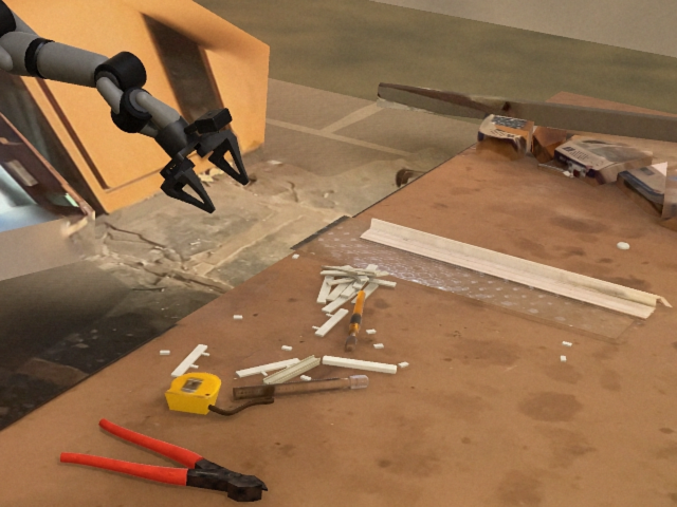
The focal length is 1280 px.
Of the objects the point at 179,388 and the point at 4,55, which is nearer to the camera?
the point at 179,388

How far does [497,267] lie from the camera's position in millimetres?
1872

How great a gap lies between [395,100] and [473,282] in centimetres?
86.0

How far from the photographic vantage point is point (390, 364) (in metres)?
1.577

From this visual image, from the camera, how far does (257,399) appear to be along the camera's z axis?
148.0cm

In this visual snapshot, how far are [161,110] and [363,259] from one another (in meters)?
0.391

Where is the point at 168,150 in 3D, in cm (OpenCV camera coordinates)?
(-26.3, -16.0, 198.4)

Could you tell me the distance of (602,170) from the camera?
226.4 cm

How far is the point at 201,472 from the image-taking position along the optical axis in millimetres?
1313

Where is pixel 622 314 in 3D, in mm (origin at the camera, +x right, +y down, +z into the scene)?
(392, 84, 1766)

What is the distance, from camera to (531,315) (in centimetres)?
174.5

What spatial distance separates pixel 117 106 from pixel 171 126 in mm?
87

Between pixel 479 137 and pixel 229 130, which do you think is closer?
pixel 229 130

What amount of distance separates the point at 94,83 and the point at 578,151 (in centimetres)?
89.5

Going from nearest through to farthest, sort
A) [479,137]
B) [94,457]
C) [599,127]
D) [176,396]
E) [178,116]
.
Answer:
1. [94,457]
2. [176,396]
3. [178,116]
4. [479,137]
5. [599,127]

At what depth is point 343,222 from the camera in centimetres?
201.1

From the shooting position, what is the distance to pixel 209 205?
6.451 feet
